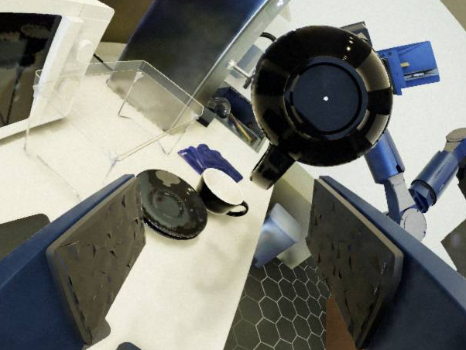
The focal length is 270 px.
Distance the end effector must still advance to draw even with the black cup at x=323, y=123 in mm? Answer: Approximately 57 millimetres.
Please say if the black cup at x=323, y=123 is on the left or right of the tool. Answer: Right.
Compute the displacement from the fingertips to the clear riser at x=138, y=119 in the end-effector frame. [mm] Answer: 148 millimetres to the left, 23 millimetres up, 342 millimetres forward.
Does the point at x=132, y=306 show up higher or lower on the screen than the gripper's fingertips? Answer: Lower.
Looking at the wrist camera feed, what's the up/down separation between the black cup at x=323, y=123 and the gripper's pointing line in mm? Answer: 29 millimetres up.
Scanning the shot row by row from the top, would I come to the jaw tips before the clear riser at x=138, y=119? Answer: No.
